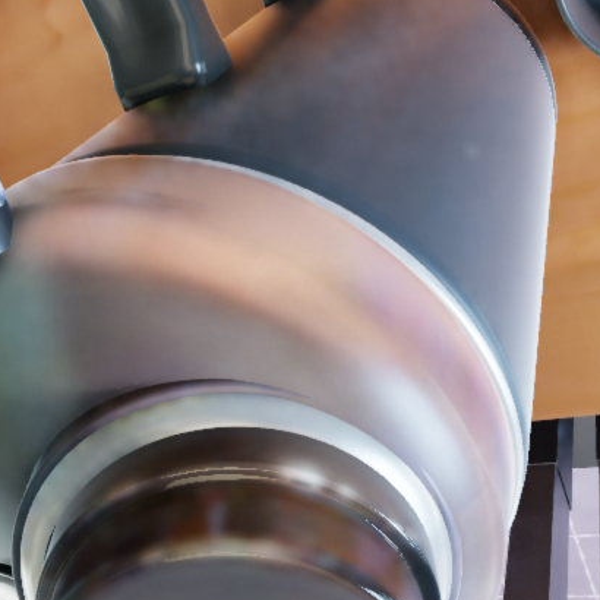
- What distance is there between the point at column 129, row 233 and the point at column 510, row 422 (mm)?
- 78 mm
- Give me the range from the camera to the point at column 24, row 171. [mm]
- 402 mm
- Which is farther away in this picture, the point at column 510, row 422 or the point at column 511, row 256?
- the point at column 511, row 256
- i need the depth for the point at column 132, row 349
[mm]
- 114 mm
